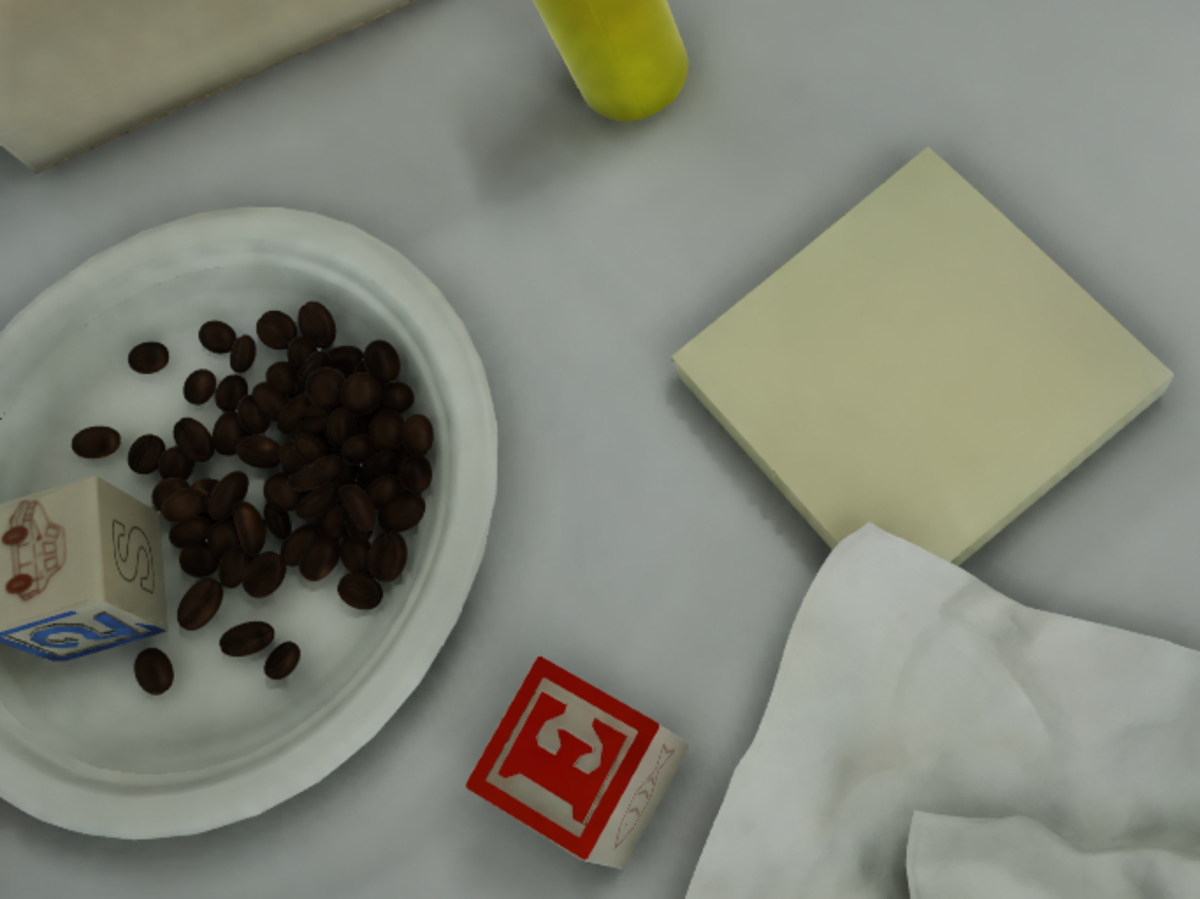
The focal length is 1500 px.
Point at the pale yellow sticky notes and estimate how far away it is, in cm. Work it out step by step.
Location: (981, 404)
Edge pixels: (780, 490), (1052, 261)
Apparent size = sqrt((1052 - 780)**2 + (490 - 261)**2) = 356 px
Physical size ~ 7.7 cm
Distance = focal length * physical size / apparent size = 1500 * 7.7 / 356 = 32.4 cm
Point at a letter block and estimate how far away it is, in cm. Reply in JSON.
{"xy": [53, 594], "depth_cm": 33.0}
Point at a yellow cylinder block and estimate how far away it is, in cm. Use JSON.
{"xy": [626, 72], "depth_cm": 35.8}
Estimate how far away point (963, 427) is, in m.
0.318
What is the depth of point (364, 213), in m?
0.386
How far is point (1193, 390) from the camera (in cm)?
32.3
